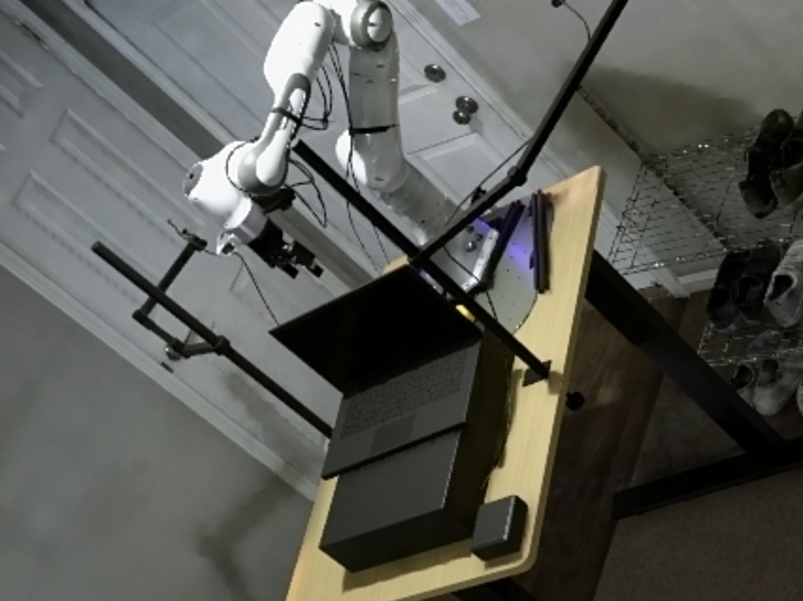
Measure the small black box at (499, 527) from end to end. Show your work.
Actual size ≈ 11.8 cm
Endpoints: (493, 559), (505, 497)
Apparent size = √((505 - 493)² + (559 - 497)²) = 63 px
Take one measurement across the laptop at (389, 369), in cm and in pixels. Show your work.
Actual size ≈ 34.4 cm
Endpoints: (357, 286), (418, 445)
Apparent size = √((418 - 357)² + (445 - 286)²) = 170 px
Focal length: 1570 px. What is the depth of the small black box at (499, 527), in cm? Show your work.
Depth = focal length · actual size / apparent size = 1570 · 11.8 / 63 = 294.1 cm
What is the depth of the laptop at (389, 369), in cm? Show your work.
Depth = focal length · actual size / apparent size = 1570 · 34.4 / 170 = 317.7 cm
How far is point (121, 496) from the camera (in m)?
4.746
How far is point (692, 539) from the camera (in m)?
4.192
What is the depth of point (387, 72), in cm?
337.0
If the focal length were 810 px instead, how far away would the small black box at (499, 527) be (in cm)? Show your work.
Depth = focal length · actual size / apparent size = 810 · 11.8 / 63 = 151.7 cm
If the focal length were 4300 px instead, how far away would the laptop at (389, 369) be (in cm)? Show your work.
Depth = focal length · actual size / apparent size = 4300 · 34.4 / 170 = 870.1 cm
